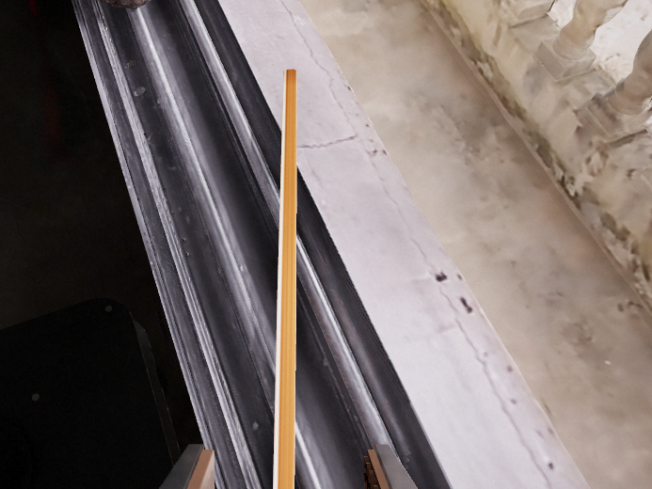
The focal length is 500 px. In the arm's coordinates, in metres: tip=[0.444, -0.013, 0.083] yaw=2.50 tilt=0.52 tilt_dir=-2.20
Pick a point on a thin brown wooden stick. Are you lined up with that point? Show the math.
Thin brown wooden stick: at (282, 477)
Going straight down, the gripper lands at: (289, 486)
Offset right in the image: about -0.002 m
Offset up in the image: about 0.003 m
Image right, in the arm's axes = (cos(yaw), sin(yaw)) = (cos(2.50), sin(2.50)) = (-0.801, 0.598)
Image up, in the arm's axes = (-sin(yaw), cos(yaw)) = (-0.598, -0.801)
Move = offset right * image right + offset up * image up = -0.002 * (-0.801, 0.598) + 0.003 * (-0.598, -0.801) = (0.000, -0.004) m
Target = tip + move = (0.444, -0.013) + (0.000, -0.004) = (0.444, -0.017) m
Length of the move = sqrt(0.000^2 + (-0.004)^2) = 0.004 m
Lined up (within 0.02 m)? 0.004 < 0.02, so yes
